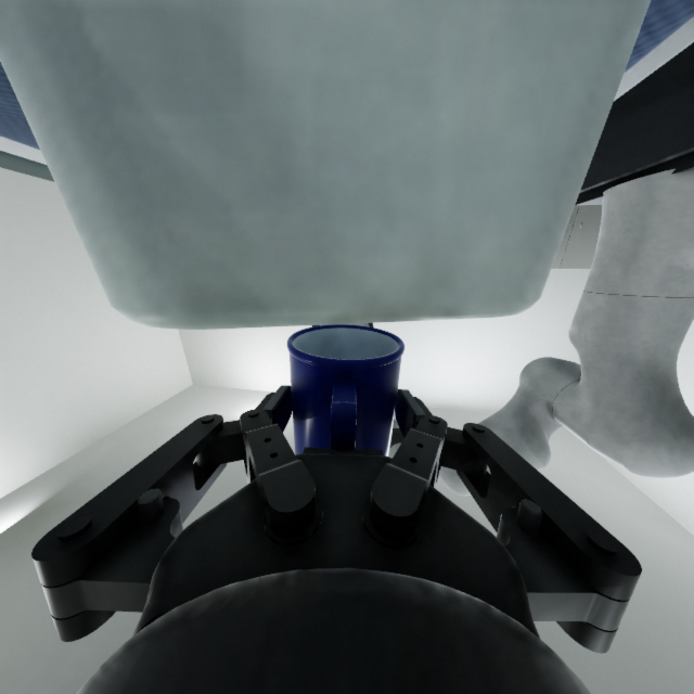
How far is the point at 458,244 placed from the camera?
6.9cm

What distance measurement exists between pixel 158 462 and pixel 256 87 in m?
0.109

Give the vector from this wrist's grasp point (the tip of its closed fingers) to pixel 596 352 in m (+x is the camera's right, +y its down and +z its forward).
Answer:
(0.380, -0.028, 0.173)

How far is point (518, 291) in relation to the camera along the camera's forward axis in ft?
0.260

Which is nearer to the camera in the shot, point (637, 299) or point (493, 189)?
point (493, 189)

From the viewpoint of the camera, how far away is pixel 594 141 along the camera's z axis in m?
0.069

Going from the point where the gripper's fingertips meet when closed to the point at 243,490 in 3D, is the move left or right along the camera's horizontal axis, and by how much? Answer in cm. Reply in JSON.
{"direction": "left", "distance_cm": 2.9}

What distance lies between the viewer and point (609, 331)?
31.0 centimetres

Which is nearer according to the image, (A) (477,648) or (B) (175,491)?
(A) (477,648)

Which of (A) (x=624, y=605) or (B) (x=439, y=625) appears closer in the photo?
(B) (x=439, y=625)

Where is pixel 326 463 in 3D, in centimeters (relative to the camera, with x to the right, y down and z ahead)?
(-0.7, 4.1, 7.5)

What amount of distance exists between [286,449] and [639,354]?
1.570ft

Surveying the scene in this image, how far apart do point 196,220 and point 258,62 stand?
0.037 meters

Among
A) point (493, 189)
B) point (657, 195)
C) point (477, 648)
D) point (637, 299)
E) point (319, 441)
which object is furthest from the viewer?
point (637, 299)

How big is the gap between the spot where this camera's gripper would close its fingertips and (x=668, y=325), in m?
0.445

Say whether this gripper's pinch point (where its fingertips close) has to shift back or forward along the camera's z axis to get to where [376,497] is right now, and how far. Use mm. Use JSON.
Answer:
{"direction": "back", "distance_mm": 97}

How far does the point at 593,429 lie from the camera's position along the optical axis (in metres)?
0.321

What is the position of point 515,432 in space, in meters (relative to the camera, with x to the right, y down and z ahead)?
(0.305, 0.154, 0.386)

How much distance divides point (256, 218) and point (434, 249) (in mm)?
54

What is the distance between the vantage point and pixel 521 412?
404 mm

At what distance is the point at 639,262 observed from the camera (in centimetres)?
27.9

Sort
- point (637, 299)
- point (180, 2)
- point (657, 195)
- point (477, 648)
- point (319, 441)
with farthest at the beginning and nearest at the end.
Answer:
point (637, 299), point (657, 195), point (319, 441), point (180, 2), point (477, 648)

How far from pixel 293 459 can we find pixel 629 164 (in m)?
0.510

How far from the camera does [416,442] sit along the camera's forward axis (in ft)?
0.260

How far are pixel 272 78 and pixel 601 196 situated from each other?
0.502m

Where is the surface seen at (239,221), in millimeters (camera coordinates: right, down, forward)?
(-29, -33, 57)

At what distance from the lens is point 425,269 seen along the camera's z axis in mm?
70
